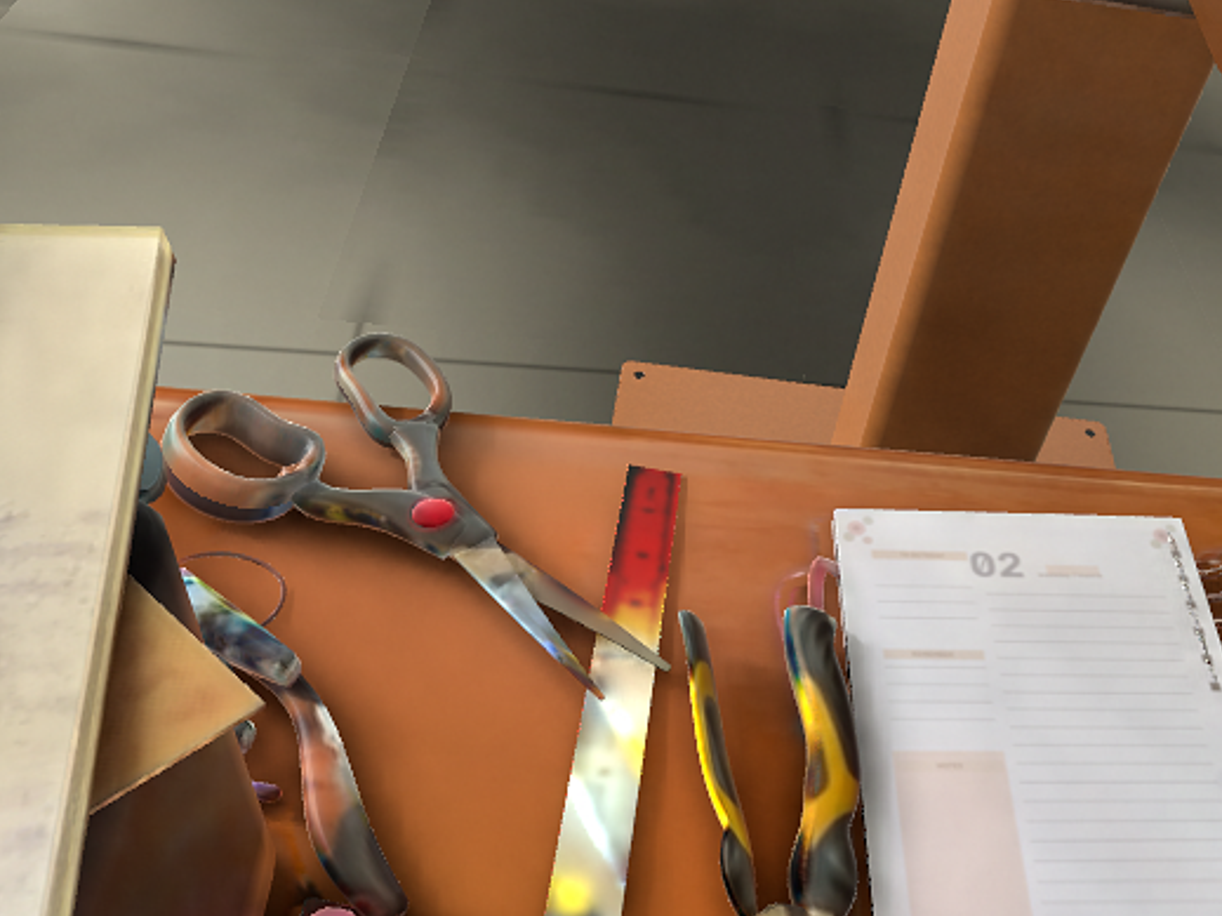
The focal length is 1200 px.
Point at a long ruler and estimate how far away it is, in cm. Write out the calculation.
Position in the image: (594, 888)
Opposite edges: (565, 803), (635, 816)
Apparent span = sqrt((635 - 565)^2 + (816 - 803)^2) = 71 px
Real span: about 2.5 cm
Distance = focal length * real span / apparent span = 1200 * 2.5 / 71 = 42.3 cm
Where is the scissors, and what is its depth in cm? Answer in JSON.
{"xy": [420, 507], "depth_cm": 48.6}
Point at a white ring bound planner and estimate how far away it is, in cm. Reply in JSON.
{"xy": [1006, 634], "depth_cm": 48.9}
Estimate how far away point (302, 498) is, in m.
0.484
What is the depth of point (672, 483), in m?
0.537
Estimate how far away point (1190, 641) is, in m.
0.494
